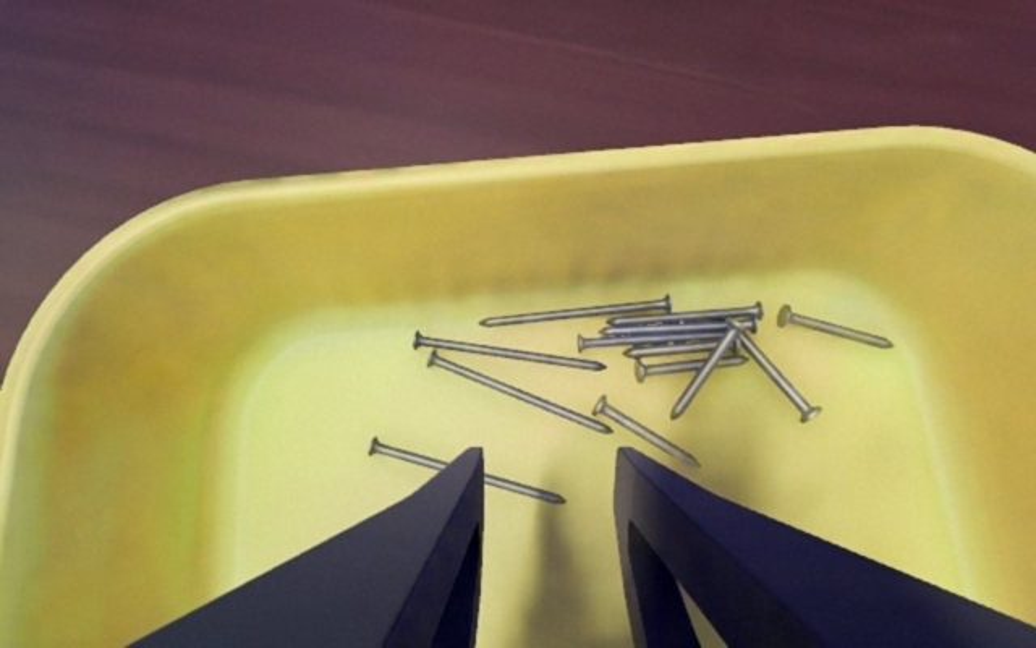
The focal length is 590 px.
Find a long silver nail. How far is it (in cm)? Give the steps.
Pixel: (445, 345)
Edge pixels: (413, 339), (598, 362)
Size in the image = √((598 - 413)² + (362 - 339)²) = 186 px
True size ≈ 5.8 cm
Depth = focal length · true size / size in the image = 590 · 5.8 / 186 = 18.4 cm
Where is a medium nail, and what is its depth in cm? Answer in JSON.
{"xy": [716, 334], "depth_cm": 18.5}
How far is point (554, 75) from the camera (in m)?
0.219
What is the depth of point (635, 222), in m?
0.155
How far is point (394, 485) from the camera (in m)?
0.180
